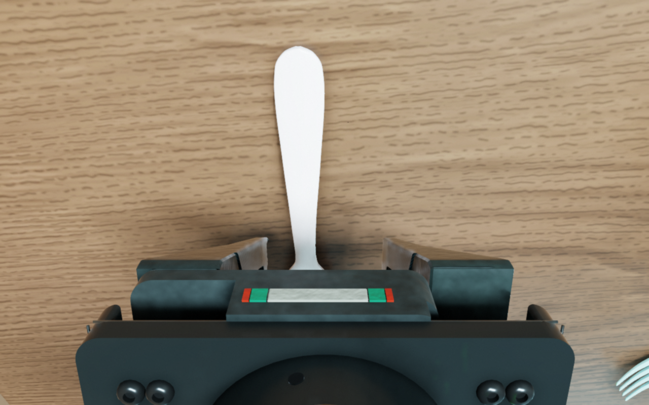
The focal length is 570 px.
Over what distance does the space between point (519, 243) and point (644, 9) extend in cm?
11.3

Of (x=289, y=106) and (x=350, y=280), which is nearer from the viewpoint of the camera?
(x=350, y=280)

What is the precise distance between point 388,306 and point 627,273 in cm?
20.7

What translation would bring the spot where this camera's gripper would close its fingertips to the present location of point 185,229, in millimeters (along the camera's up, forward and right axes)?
(8, 43, -64)

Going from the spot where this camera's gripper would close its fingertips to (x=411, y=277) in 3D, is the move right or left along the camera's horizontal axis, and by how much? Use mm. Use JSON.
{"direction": "right", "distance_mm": 20}

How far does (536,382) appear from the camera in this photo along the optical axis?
0.388 ft

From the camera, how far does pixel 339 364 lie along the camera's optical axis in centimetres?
11.3

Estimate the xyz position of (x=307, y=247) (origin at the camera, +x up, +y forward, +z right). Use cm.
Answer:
(-2.0, 25.4, -0.8)

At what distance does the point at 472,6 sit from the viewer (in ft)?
0.641

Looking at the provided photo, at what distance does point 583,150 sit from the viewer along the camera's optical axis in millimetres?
233

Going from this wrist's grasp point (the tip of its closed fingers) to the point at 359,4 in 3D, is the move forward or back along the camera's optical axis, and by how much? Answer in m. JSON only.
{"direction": "back", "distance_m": 0.023}

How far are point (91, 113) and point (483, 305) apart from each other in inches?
6.54

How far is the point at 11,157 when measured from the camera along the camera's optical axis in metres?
0.237

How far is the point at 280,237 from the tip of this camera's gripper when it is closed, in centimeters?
5.1

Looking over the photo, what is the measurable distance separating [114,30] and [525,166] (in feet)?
0.554

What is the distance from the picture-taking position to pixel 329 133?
22.9 cm

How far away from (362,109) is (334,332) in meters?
0.124

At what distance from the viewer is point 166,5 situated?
19.6cm

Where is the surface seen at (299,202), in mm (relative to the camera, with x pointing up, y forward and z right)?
(0, 237, -10)

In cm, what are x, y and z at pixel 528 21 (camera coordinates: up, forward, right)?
(6.3, 19.9, 7.1)

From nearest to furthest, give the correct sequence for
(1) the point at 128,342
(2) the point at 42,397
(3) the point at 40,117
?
(1) the point at 128,342
(3) the point at 40,117
(2) the point at 42,397

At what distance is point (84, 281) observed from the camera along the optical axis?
285 mm

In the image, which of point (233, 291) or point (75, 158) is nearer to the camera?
point (233, 291)

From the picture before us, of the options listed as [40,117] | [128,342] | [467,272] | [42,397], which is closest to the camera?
[128,342]

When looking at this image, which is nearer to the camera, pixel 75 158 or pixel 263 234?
pixel 75 158

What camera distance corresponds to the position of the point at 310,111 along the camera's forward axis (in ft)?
0.705

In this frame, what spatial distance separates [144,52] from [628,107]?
0.184m
